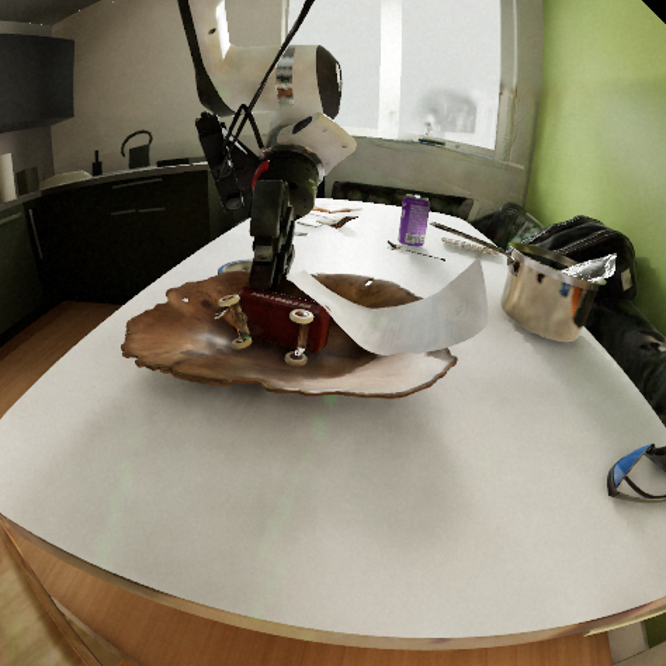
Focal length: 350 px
Question: At what distance from the camera does the silver metal pot located at [538, 297] appear, in meters? Digits only.
Answer: 0.437

Question: Tell me: the crinkly wrapper located at [600, 270] or the toy cart located at [245, 318], which is nearer the camera?
Answer: toy cart

Question: How far from the camera would you say the white paper located at [371, 328] is, in meters? Digits only.
Answer: 0.356

Question: Which sits in front relative to the camera, the spot at pixel [401, 380] or the purple soda can located at [409, 212]?
Answer: spot at pixel [401, 380]

Question: Of the spot at pixel [86, 491] and the spot at pixel [477, 448], which sits deeper in the scene?
Answer: spot at pixel [477, 448]

Question: Taking 0.15 metres as the threshold, is the spot at pixel [228, 479] beyond it from the camera? Answer yes or no.
Answer: Yes

Question: Next, the distance between the silver metal pot located at [538, 297] and the toy cart located at [245, 318]. [meters] Digits only.
Answer: 0.396

